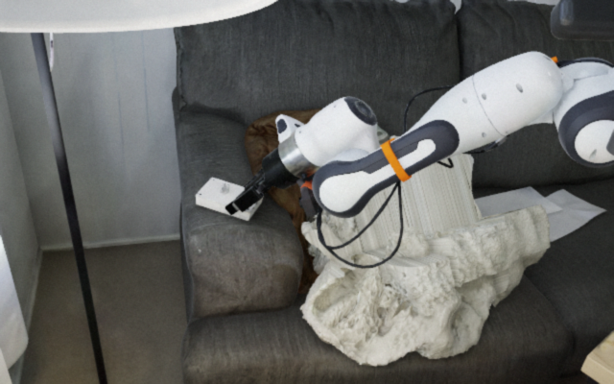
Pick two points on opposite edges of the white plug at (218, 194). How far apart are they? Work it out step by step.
True span: about 6.6 cm
Edge pixels: (214, 210), (223, 180)
Apparent span = sqrt((223 - 214)^2 + (210 - 180)^2) = 31 px
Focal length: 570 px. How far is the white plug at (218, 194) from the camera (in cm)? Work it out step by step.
Depth = focal length * true span / apparent span = 570 * 6.6 / 31 = 121.4 cm
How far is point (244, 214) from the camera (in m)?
1.152
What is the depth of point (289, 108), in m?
1.494
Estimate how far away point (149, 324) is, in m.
1.762
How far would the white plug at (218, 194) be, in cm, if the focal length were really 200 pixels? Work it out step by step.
Depth = focal length * true span / apparent span = 200 * 6.6 / 31 = 42.6 cm
